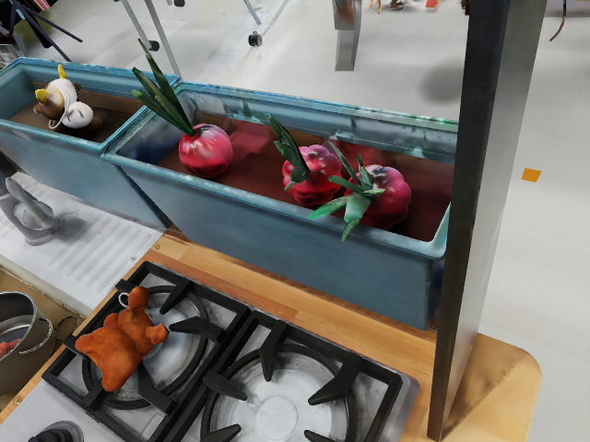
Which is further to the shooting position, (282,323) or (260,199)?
(282,323)

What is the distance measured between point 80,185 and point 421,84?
143.7 centimetres

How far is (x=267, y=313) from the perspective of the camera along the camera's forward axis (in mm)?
389

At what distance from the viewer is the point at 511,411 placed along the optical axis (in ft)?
1.018

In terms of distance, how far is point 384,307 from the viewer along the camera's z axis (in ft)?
1.009

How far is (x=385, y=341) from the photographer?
1.194 feet

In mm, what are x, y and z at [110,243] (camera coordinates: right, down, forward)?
(-219, 27, 514)

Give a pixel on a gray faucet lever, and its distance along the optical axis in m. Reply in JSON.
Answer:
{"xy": [29, 212], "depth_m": 0.483}

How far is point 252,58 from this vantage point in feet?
6.701

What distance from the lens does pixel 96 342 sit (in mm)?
338

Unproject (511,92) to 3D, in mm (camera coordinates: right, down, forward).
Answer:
(70, -42, 141)

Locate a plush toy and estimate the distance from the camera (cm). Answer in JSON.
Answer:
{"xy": [61, 93], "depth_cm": 38.8}

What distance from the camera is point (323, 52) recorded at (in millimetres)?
1944

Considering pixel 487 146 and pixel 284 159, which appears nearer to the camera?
pixel 487 146

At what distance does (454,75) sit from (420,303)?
5.093 ft

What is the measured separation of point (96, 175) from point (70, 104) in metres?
0.068

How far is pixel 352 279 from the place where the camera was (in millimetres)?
295

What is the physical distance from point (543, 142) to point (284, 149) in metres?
1.334

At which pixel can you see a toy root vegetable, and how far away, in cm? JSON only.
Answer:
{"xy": [198, 151], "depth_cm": 31.2}

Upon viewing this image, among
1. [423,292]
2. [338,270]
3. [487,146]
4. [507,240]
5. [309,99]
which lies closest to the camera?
[487,146]
